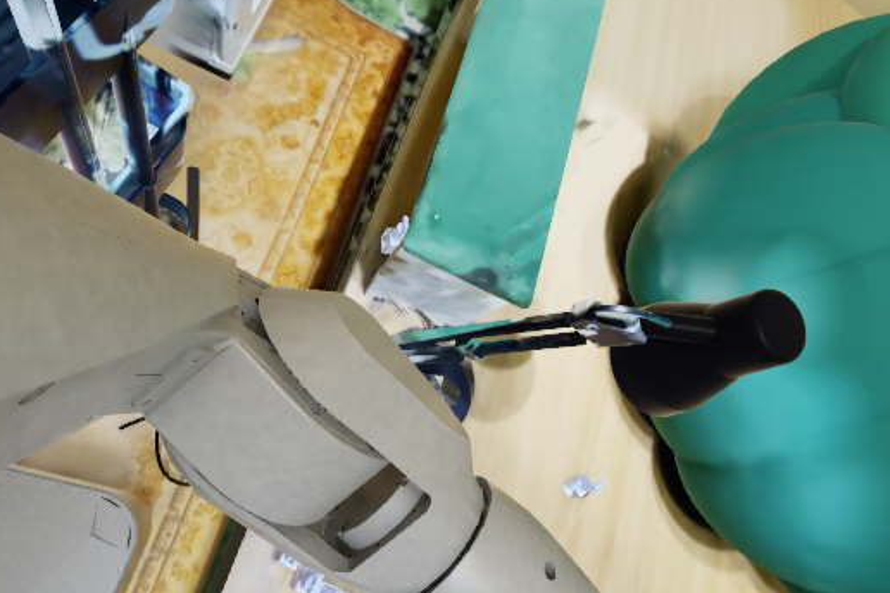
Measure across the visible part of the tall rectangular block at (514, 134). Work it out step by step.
Real size ≈ 14.8 cm
Edge pixels: (446, 108), (567, 154)
Size in pixels = √((567 − 446)² + (154 − 108)²) = 129 px
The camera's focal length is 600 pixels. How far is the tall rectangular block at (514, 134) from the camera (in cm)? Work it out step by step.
Distance = focal length × real size / size in pixels = 600 × 14.8 / 129 = 68.8 cm
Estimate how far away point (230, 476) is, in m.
0.268
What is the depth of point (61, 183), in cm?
17.3
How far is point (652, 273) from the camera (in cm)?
73.7
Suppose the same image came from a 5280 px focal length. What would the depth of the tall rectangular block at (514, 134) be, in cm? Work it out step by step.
Distance = focal length × real size / size in pixels = 5280 × 14.8 / 129 = 605.8 cm
